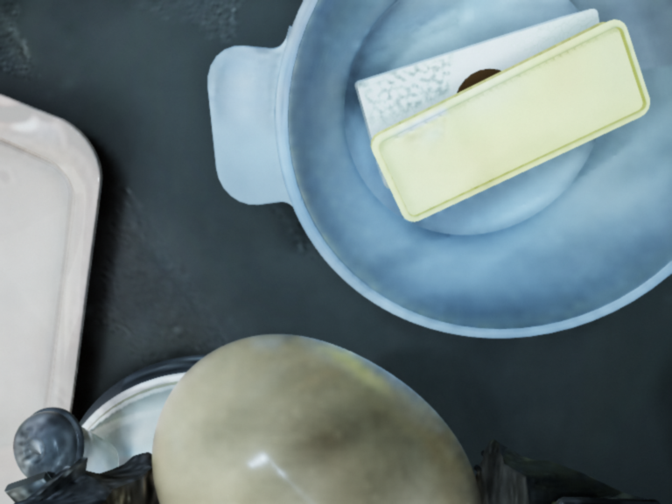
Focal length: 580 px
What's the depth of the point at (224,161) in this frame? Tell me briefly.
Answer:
Measured from the camera, the point at (224,161) is 148 mm away.
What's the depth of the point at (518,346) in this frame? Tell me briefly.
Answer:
Measured from the camera, the point at (518,346) is 220 mm away.
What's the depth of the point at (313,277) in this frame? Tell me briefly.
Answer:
Measured from the camera, the point at (313,277) is 213 mm away.
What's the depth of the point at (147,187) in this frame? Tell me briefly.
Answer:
Measured from the camera, the point at (147,187) is 203 mm away.
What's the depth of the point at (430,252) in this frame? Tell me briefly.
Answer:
Measured from the camera, the point at (430,252) is 193 mm away.
